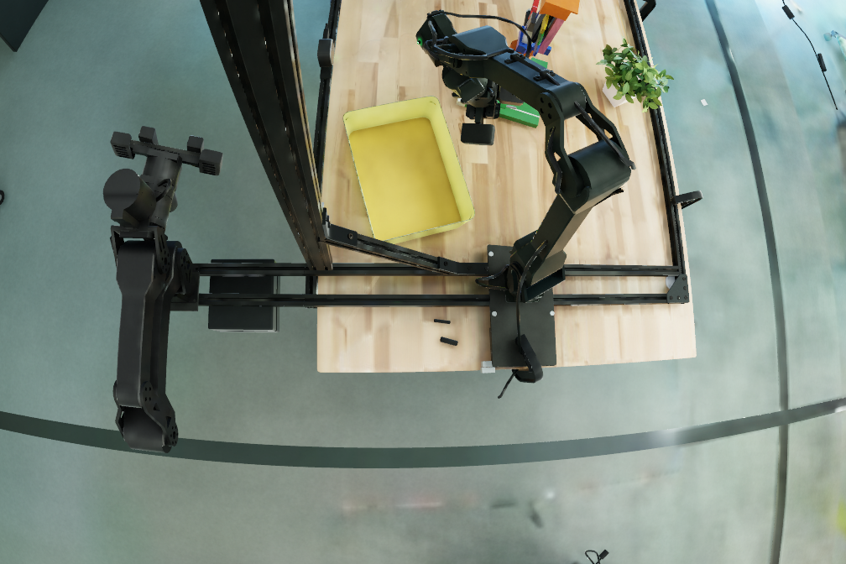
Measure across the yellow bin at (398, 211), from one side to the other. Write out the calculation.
Real span ≈ 18.6 cm
Edges: (358, 181), (457, 155)
Span in pixels = sqrt((457 - 358)^2 + (181 - 155)^2) = 102 px
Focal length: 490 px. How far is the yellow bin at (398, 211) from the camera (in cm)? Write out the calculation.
Distance from the camera = focal length * real span / span in pixels = 490 * 18.6 / 102 = 89.4 cm
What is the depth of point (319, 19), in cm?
175.4
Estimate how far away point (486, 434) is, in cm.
161.3
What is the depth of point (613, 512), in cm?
165.6
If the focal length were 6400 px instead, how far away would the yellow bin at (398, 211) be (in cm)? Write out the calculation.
Distance from the camera = focal length * real span / span in pixels = 6400 * 18.6 / 102 = 1167.1 cm
